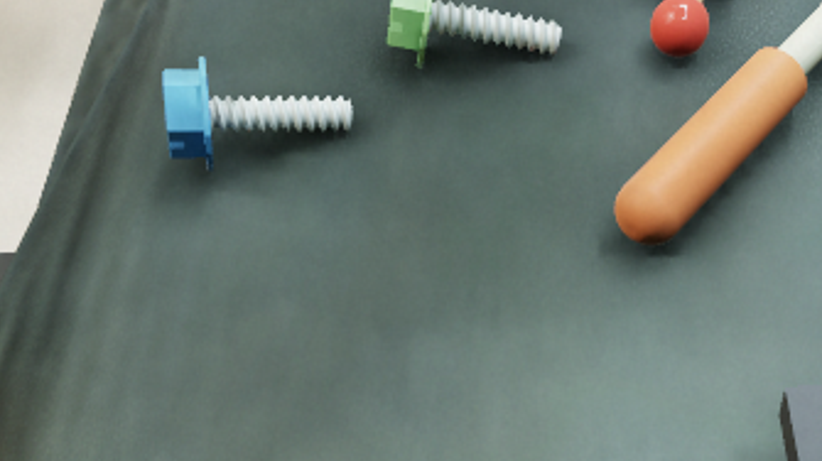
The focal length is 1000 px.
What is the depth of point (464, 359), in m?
0.29
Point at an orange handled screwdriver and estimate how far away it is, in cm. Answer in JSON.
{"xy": [739, 111], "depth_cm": 30.5}
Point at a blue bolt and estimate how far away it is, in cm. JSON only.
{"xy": [195, 128], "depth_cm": 31.5}
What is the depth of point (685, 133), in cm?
30.2
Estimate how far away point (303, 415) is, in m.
0.28
